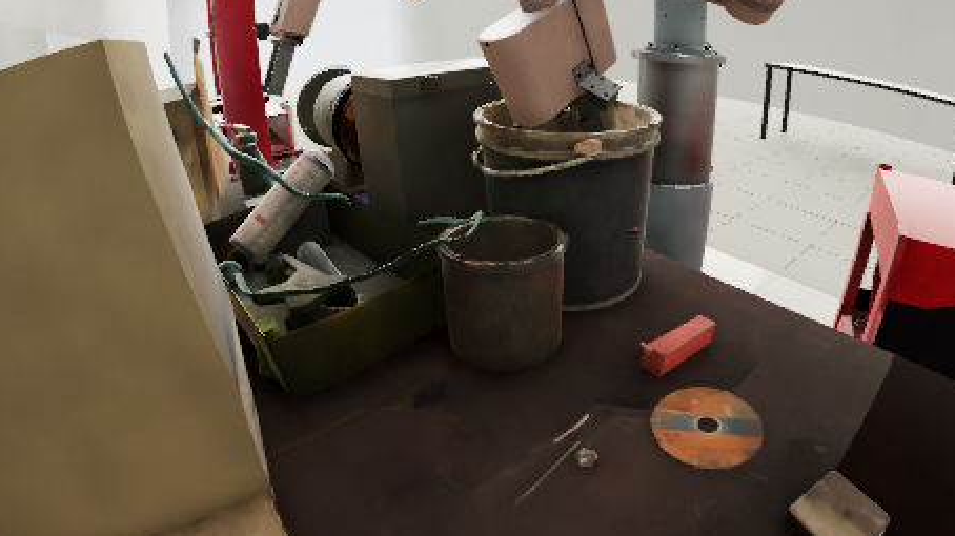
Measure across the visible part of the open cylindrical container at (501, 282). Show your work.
True span ≈ 14.3 cm
Edge pixels: (501, 217), (501, 369)
Apparent span = 369 − 217 = 152 px
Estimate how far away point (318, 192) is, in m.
0.616
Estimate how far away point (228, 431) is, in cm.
24.4
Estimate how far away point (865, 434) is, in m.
0.316
